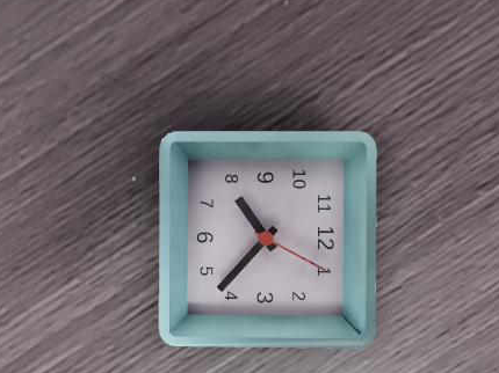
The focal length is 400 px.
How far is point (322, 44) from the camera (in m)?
0.141
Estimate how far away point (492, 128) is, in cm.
14.0
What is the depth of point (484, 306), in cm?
14.0
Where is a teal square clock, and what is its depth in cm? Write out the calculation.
Location: (298, 280)
Endpoints: (158, 239), (375, 239)
Size in the image = 375 − 158 = 217 px
True size ≈ 5.9 cm
Depth = focal length × true size ÷ size in the image = 400 × 5.9 ÷ 217 = 10.9 cm
